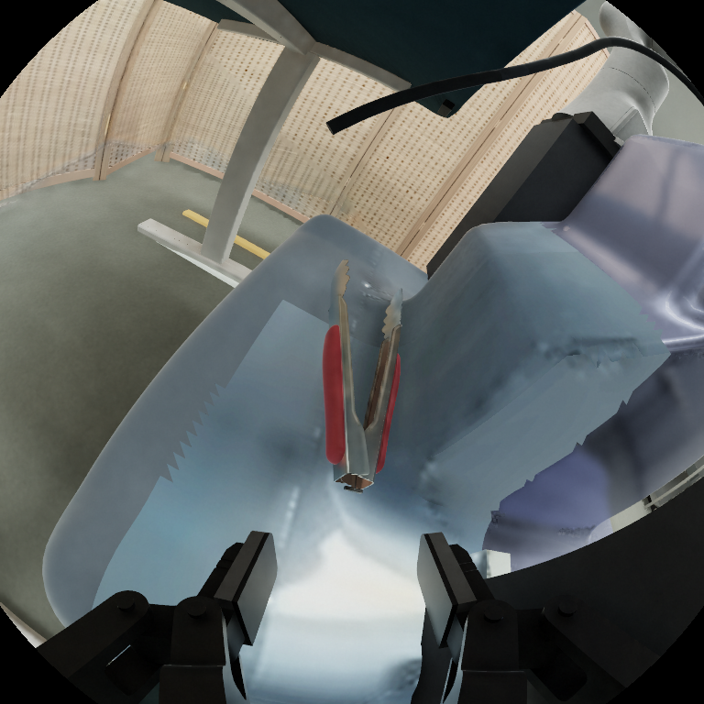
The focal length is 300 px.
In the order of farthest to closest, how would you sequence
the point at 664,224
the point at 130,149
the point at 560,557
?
the point at 130,149, the point at 664,224, the point at 560,557

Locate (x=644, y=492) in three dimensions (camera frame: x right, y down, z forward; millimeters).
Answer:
(323, 155, 189)

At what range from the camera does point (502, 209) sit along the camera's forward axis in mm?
316

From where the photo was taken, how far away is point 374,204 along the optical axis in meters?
1.215

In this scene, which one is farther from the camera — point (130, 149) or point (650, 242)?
point (130, 149)

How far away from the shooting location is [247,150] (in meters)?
0.579

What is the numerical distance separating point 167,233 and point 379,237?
91.0 cm

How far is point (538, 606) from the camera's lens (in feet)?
0.239

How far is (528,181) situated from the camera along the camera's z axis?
0.934 ft

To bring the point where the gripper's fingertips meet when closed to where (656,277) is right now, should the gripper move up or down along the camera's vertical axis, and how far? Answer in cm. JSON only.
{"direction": "up", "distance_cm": 12.3}

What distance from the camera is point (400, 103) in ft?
0.620

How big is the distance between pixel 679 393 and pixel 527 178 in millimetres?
299

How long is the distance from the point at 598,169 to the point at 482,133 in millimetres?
995

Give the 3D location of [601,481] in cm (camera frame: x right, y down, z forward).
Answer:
(21.1, 11.0, 17.3)

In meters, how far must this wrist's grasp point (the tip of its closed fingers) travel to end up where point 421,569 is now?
0.026

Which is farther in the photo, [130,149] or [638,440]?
[130,149]

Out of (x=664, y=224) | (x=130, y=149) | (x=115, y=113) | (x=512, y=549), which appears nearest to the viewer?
(x=664, y=224)

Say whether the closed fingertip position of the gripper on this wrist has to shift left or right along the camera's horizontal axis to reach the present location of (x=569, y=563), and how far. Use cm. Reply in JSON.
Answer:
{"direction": "right", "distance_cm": 8.9}

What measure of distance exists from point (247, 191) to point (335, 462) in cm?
73.3

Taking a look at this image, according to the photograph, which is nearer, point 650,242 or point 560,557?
point 560,557

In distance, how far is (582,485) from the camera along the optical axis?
0.178 m

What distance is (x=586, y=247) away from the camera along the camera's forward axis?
0.641 ft

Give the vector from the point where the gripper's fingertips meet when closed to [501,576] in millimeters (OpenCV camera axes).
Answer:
(72, 33, 14)

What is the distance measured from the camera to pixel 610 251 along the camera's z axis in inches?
6.68

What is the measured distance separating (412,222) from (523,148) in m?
0.963

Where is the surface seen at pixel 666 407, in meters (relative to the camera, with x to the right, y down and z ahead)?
(0.209, 0.037, 0.116)

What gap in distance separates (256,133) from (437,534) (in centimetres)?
78.5
